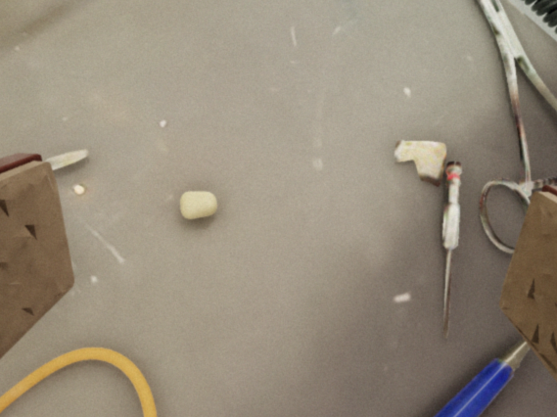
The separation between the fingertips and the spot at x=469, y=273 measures 90 mm.
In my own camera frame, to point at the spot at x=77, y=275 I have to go down.
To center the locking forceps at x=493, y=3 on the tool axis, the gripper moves 81 mm right and 48 mm up.
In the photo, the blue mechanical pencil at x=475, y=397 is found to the right of the gripper.
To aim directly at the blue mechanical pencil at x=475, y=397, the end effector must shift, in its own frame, down.
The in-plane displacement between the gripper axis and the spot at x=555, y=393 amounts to 82 mm right and 71 mm down.
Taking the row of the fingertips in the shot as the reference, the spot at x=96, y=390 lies below it.
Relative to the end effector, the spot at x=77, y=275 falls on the left.
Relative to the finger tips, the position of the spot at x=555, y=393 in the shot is lower.
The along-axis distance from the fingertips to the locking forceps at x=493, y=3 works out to 128 mm.
